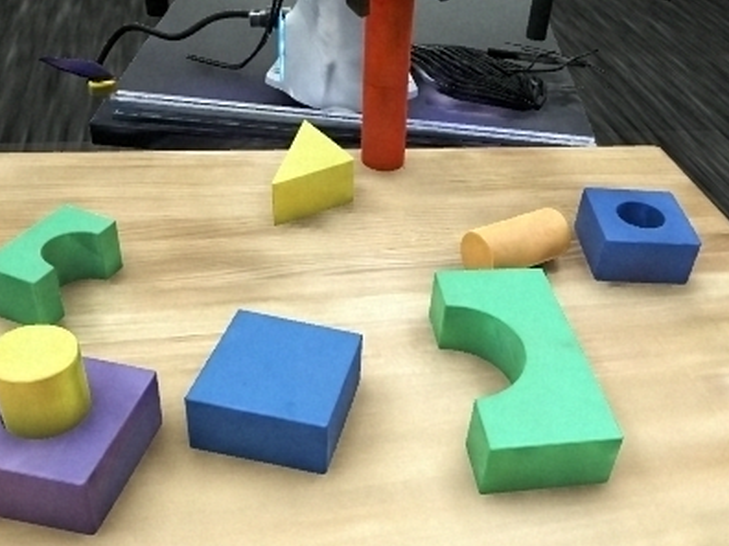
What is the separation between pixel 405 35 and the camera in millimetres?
619

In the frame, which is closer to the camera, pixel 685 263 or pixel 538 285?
pixel 538 285

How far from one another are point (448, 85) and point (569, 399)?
0.700 m

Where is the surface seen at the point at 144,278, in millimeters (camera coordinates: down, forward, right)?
(4, 548, -144)

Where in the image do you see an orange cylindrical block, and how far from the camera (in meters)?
(536, 239), 0.558 meters

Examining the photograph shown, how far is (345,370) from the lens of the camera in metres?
0.433

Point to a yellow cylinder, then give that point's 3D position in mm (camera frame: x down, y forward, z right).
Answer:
[34, 405], at (60, 374, -146)

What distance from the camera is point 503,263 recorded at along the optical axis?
1.793ft

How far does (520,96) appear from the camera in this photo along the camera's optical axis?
103.1 cm

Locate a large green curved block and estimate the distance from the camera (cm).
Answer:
(523,438), 39.8 cm

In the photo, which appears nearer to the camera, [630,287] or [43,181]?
[630,287]

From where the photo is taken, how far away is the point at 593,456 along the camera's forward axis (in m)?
0.407

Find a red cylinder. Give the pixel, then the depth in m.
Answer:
(383, 54), 0.622 m

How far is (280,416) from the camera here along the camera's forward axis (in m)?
0.404

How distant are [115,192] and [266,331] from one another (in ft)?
0.785

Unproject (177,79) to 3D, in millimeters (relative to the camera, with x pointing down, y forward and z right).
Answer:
(-245, 1048, -233)

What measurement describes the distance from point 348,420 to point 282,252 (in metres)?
0.168

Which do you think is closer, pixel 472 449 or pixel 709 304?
pixel 472 449

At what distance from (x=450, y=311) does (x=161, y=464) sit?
0.609 ft

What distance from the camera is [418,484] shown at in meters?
0.419

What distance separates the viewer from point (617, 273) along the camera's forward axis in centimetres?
57.1
